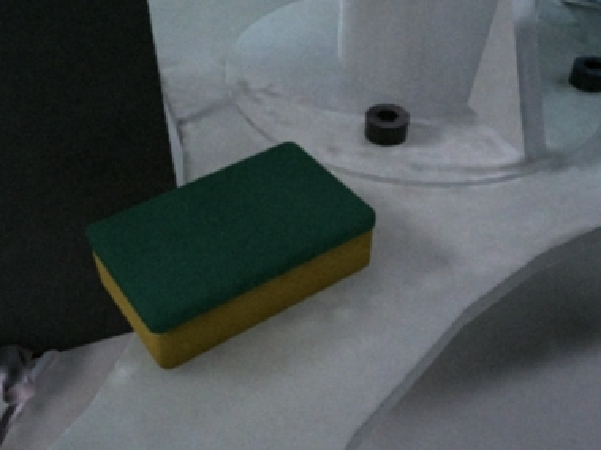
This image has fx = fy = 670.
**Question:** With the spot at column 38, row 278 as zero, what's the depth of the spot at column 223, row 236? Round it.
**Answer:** -8 cm

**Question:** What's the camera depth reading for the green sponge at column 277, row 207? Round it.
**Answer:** 28 cm

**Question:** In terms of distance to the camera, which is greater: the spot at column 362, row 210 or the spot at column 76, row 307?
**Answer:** The spot at column 76, row 307

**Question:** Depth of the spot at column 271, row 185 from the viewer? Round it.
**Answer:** 29 cm

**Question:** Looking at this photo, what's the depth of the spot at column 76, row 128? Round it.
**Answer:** 29 cm

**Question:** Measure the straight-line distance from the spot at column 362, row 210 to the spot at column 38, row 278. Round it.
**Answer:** 18 cm

